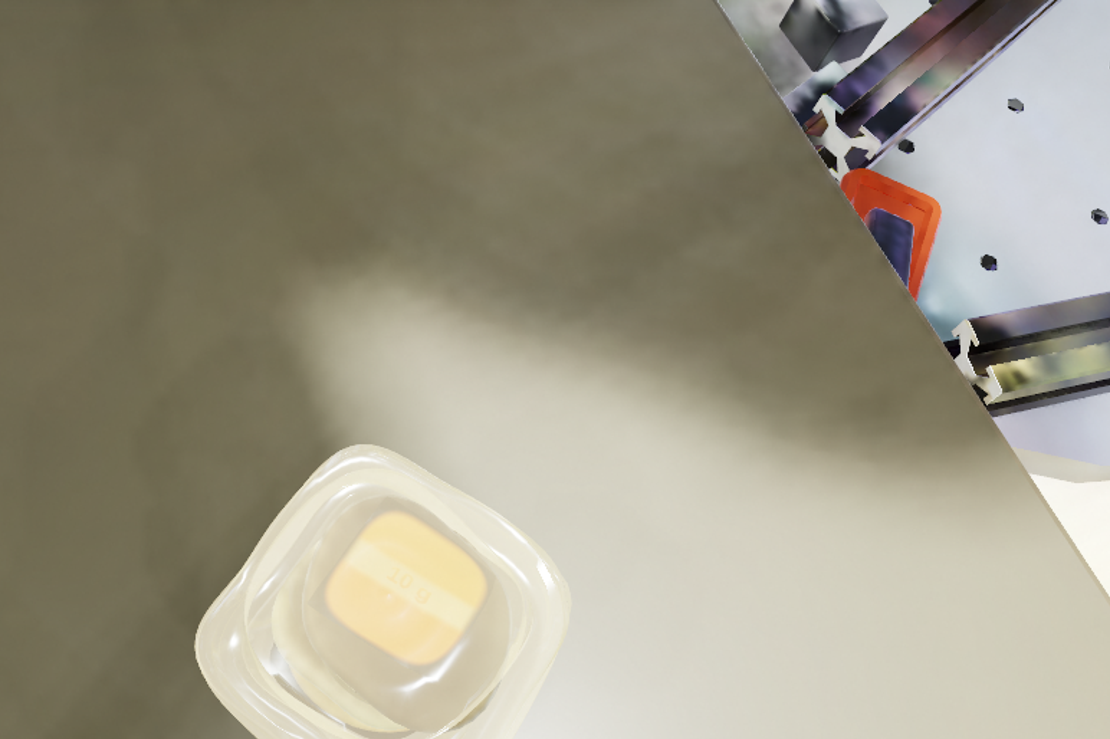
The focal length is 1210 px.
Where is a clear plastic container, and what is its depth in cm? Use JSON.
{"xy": [463, 620], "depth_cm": 14.1}
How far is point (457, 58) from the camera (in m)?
0.21
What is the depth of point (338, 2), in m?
0.21
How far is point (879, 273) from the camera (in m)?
0.20
